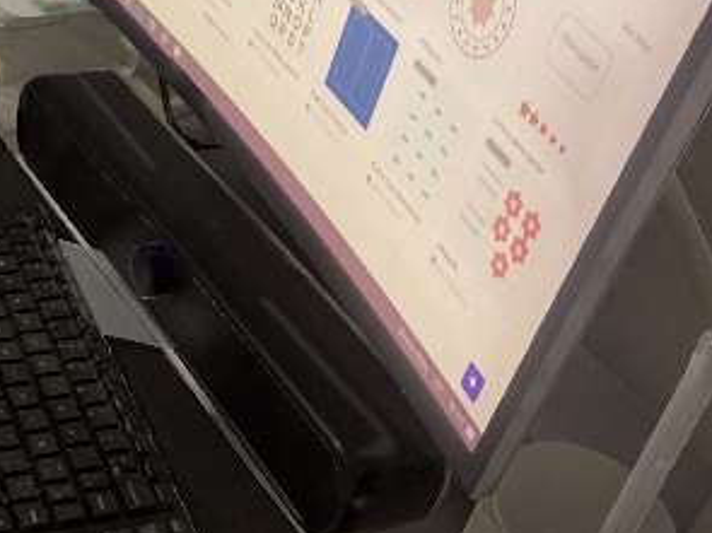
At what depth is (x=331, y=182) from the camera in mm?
650

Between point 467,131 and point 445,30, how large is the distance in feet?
0.149

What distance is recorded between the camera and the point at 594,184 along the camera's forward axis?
498 mm

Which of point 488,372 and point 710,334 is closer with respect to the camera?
point 710,334

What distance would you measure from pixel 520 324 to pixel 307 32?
20.5 cm

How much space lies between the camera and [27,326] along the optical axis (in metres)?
0.731

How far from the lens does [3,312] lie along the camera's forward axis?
737 millimetres

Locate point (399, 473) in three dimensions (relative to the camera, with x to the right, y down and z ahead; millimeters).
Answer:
(21, 102, 661)

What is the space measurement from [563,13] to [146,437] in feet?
1.024

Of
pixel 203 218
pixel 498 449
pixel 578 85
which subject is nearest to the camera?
pixel 578 85

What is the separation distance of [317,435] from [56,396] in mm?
141

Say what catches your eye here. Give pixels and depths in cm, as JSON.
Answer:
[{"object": "black soundbar speaker", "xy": [240, 309], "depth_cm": 72.1}]

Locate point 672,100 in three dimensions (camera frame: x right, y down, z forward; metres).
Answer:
(0.105, -0.055, 0.465)

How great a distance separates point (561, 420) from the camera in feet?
2.289

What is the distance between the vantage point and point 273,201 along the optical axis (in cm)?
69.2

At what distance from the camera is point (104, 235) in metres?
0.831

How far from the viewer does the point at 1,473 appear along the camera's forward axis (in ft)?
2.092

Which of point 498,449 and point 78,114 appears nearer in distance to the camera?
point 498,449
